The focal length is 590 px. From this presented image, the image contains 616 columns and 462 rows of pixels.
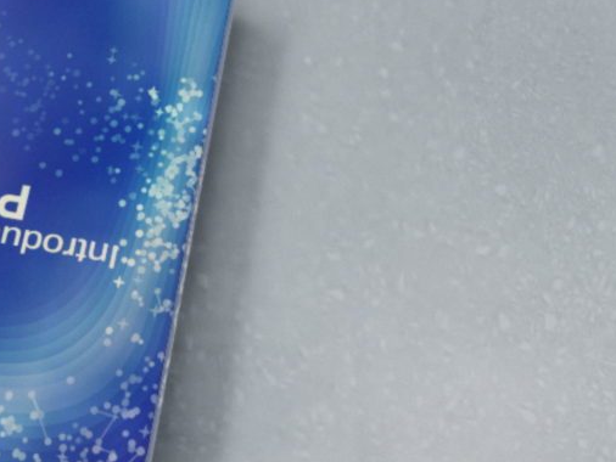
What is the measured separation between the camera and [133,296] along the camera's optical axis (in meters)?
0.240

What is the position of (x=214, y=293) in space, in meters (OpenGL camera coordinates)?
(-0.045, -0.029, -0.280)

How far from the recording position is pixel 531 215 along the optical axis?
1.005 ft

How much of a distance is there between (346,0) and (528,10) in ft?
0.313

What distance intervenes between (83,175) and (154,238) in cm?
4.2

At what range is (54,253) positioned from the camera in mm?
238

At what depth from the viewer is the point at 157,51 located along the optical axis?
0.257 meters

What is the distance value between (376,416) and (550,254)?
0.114 metres

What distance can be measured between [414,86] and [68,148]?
174 millimetres

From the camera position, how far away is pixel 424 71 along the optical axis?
0.311 m

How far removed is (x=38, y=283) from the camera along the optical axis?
235mm

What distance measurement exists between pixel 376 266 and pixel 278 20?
13.6 cm

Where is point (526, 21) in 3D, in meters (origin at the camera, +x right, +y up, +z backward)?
(0.112, 0.111, -0.322)

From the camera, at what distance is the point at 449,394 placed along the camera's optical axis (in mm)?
288

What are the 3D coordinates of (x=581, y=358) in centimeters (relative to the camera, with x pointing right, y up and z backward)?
(12.3, -5.7, -29.9)

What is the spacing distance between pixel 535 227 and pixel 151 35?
20.4cm

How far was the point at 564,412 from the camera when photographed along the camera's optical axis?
29.4cm

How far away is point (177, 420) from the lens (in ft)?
0.883
